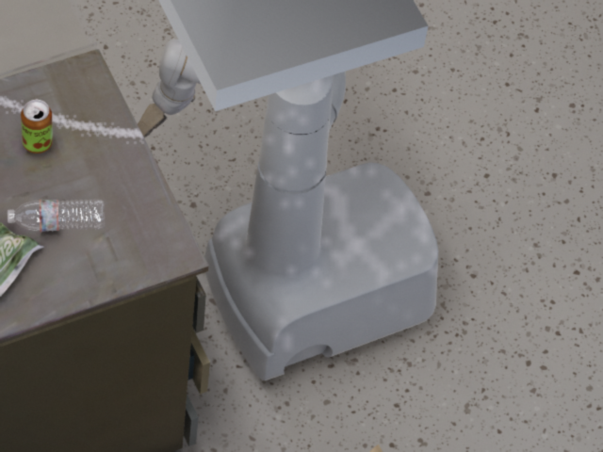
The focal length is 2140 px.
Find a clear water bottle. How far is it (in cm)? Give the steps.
Pixel: (47, 220)
Endpoints: (14, 217), (104, 213)
Size in pixels = sqrt((104 - 14)^2 + (217 - 213)^2) = 90 px
Actual size ≈ 18.7 cm
Depth = focal length * actual size / size in pixels = 2140 * 18.7 / 90 = 444.6 cm
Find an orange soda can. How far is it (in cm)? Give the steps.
Pixel: (30, 124)
Endpoints: (21, 126), (52, 126)
Size in pixels = 52 - 21 = 31 px
Actual size ≈ 6.4 cm
Depth = focal length * actual size / size in pixels = 2140 * 6.4 / 31 = 441.8 cm
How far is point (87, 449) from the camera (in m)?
4.896
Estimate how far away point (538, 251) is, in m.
5.577
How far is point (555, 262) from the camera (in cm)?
556.4
